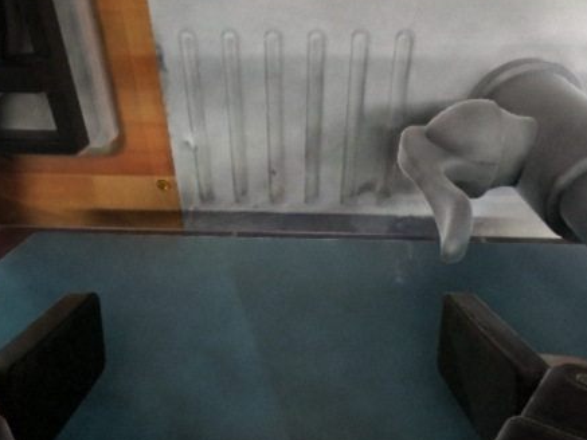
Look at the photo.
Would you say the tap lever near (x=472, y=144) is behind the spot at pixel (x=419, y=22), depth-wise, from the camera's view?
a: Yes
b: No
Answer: b
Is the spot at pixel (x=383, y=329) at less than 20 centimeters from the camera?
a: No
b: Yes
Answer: b
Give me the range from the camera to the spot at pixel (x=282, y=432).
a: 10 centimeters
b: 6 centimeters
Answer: a
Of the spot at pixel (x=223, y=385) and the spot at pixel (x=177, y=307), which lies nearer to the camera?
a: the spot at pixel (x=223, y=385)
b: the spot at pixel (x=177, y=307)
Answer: a
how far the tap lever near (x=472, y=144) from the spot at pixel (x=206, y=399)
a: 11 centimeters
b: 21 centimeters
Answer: a
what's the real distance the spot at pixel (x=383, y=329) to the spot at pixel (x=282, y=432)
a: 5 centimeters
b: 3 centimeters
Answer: a
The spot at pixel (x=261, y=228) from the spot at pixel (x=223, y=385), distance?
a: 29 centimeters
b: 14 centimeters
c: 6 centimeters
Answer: b
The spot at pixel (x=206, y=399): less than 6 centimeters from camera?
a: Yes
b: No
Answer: b
